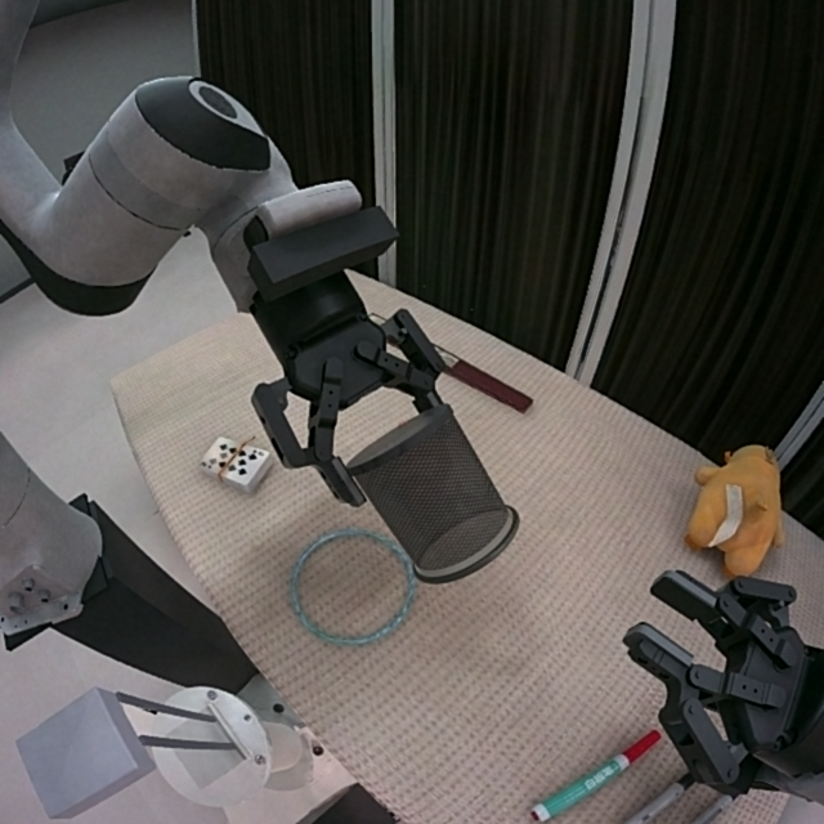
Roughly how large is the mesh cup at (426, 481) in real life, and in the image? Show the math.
Physical span ≈ 11.5 cm
Opposite edges: (393, 428), (481, 568)
Span in the image = √((481 − 393)² + (568 − 428)²) = 165 px
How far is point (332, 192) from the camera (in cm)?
20.8
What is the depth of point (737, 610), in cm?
15.4
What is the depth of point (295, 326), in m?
0.25
